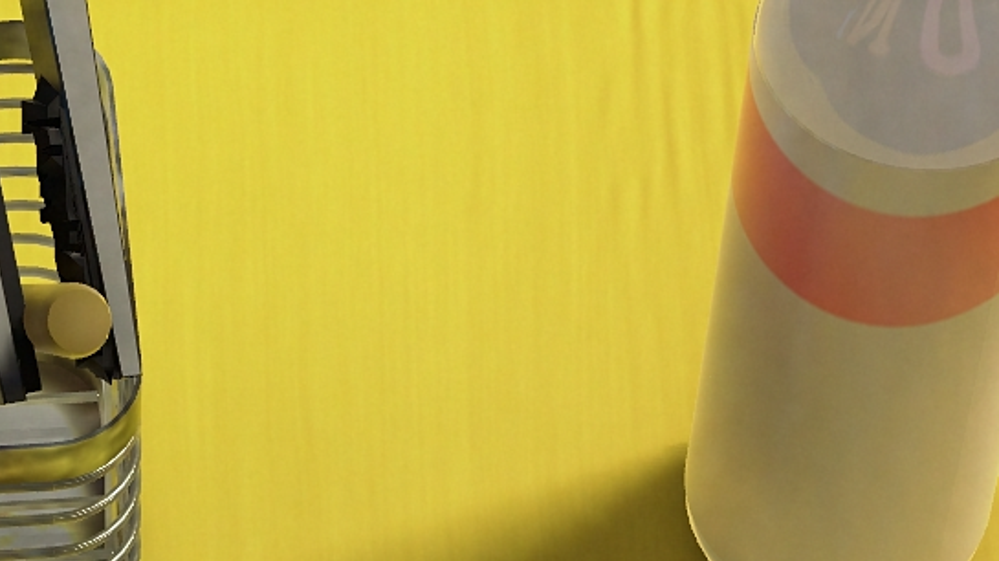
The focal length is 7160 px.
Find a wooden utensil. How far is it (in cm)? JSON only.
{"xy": [50, 308], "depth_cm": 116.4}
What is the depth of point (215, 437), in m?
1.413
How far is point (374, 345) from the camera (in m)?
1.428
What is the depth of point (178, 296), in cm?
143.4
